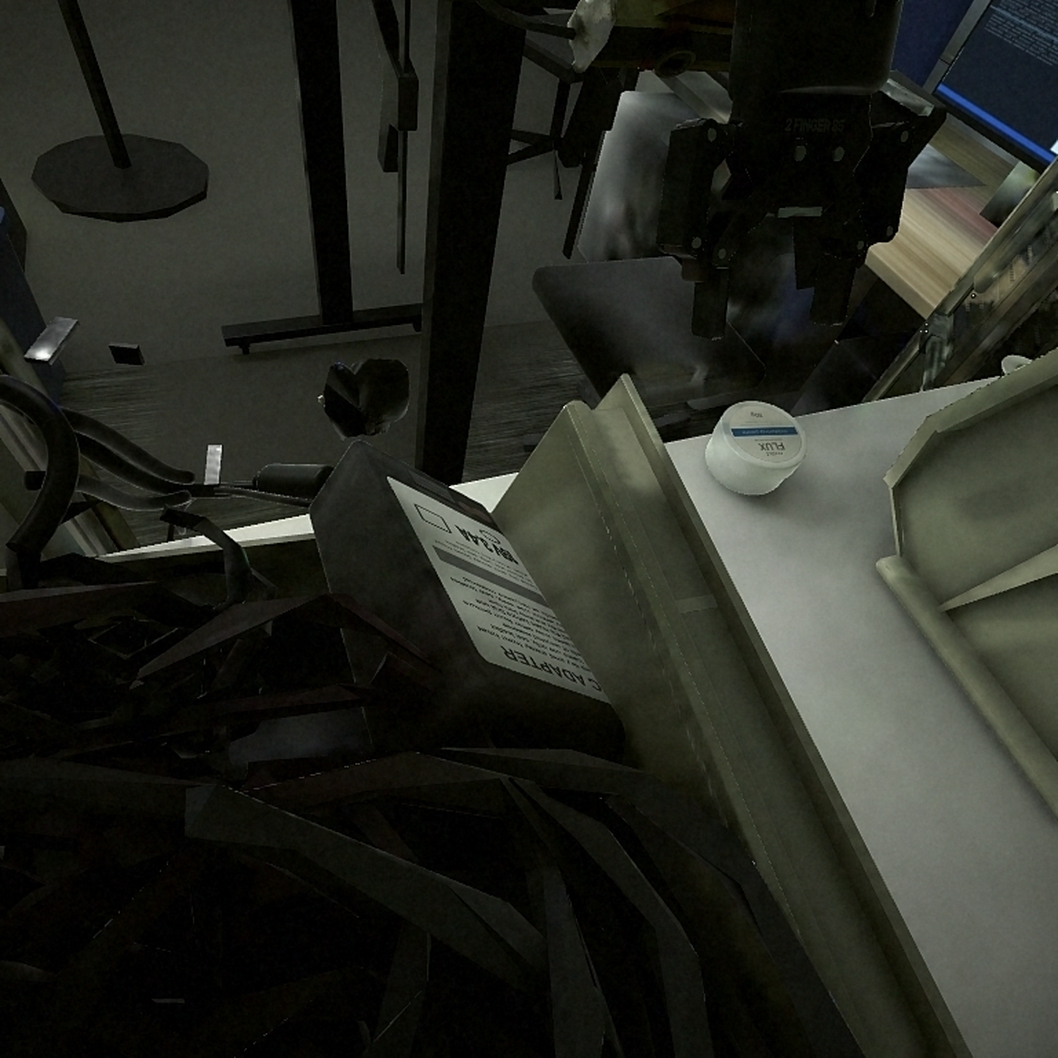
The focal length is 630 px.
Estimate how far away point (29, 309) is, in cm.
149.8
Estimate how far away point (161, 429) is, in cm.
165.1
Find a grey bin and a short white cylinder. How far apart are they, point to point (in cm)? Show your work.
Grey bin: pixel (712, 708), depth ≈ 11.4 cm
Short white cylinder: pixel (741, 463), depth ≈ 37.1 cm
Difference across the image ≈ 11.7 cm
Depth difference = 37.1 - 11.4 = 25.7 cm
Straight-line distance = √(difference across the image² + depth difference²) = √(11.7² + 25.7²) = 28.2 cm
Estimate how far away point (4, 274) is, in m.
1.38
